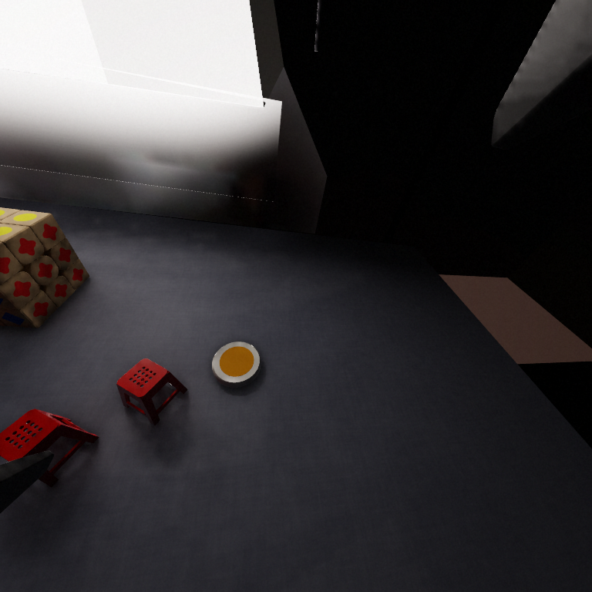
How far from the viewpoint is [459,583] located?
0.154 m

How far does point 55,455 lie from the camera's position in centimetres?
17.0

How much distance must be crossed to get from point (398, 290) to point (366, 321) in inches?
4.11

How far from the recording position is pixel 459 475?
0.199m

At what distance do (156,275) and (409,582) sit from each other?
0.387 m

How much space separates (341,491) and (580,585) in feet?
0.570

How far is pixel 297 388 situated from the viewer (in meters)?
0.234

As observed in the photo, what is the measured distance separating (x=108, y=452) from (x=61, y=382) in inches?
3.32

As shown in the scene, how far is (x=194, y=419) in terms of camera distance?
0.200 m

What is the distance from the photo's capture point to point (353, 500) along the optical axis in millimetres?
176

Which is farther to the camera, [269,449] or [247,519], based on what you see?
[269,449]

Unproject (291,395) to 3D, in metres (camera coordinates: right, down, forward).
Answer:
(-0.004, 0.099, 0.227)

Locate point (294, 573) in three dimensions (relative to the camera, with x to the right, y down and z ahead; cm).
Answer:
(-0.1, 17.7, 14.6)

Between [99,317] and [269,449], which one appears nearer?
[269,449]

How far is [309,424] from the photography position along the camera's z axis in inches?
8.30

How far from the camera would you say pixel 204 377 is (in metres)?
0.228

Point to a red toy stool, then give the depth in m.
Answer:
[7,452], 0.138 m

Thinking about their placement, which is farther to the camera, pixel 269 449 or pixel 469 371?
pixel 469 371
